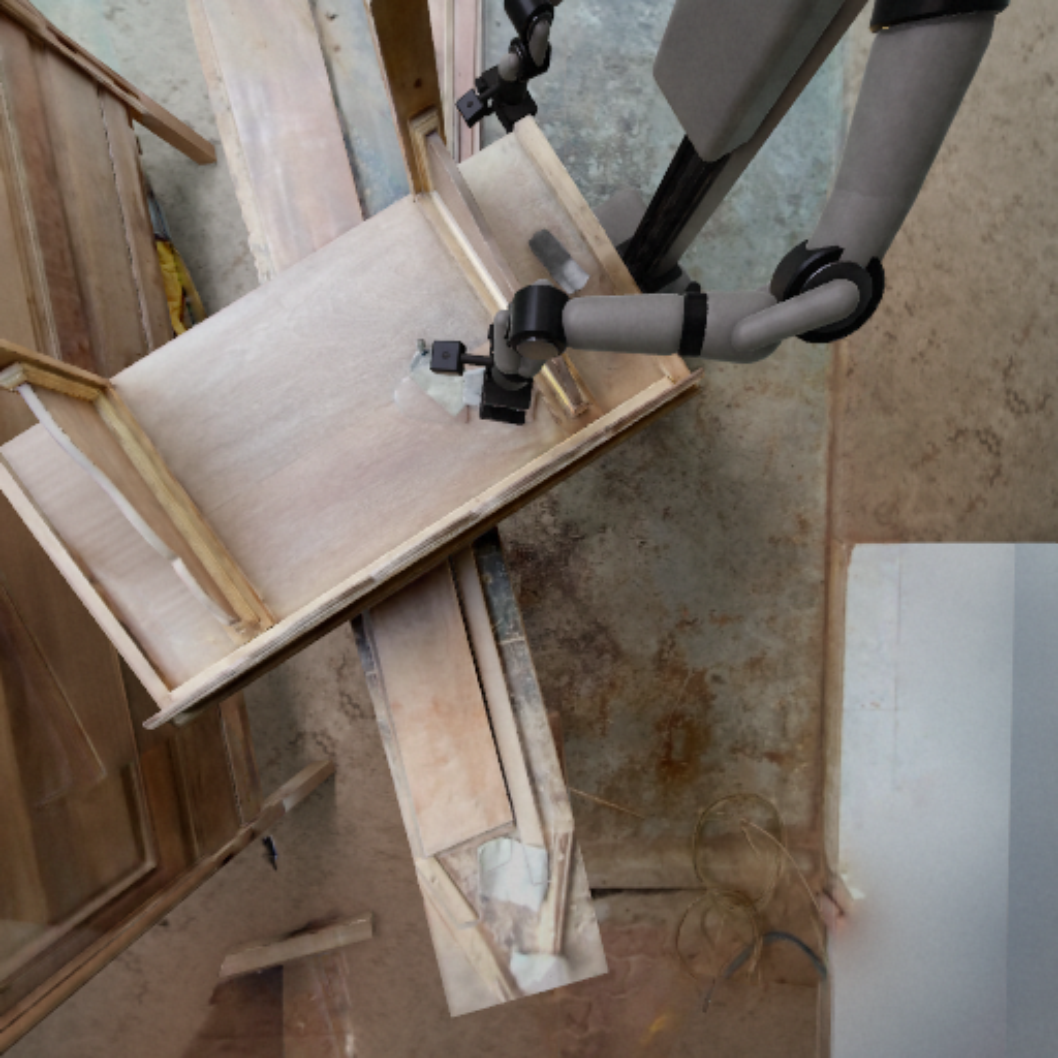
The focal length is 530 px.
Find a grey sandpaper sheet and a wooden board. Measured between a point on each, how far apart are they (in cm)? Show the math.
Grey sandpaper sheet: pixel (575, 277), depth ≈ 87.8 cm
Wooden board: pixel (308, 215), depth ≈ 85.9 cm
Offset in the image plane ≈ 44.6 cm
Depth offset = 87.8 - 85.9 = 1.9 cm
Distance = sqrt(offset in the image plane^2 + depth offset^2) = sqrt(44.6^2 + 1.9^2) = 44.6 cm
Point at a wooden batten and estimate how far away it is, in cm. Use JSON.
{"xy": [494, 682], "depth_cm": 91.0}
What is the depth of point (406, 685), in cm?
88.7
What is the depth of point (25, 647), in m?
0.973
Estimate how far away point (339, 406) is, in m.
0.860
